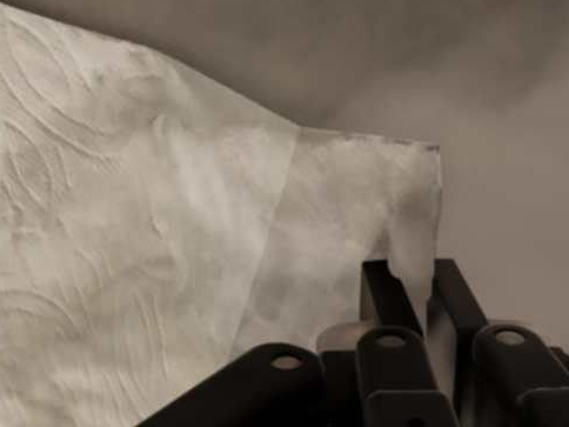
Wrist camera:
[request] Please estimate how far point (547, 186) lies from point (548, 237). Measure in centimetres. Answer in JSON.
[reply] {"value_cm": 1.8}
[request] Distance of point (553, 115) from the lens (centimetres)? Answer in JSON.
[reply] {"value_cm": 20.6}
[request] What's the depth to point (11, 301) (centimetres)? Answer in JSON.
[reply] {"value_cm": 21.4}
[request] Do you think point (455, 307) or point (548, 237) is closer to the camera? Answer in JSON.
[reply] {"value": "point (455, 307)"}
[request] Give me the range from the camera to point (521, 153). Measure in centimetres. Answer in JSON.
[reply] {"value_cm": 21.3}
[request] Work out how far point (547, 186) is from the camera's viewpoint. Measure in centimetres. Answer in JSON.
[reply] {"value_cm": 21.8}
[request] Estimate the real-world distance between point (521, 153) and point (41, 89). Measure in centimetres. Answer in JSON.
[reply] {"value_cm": 13.0}
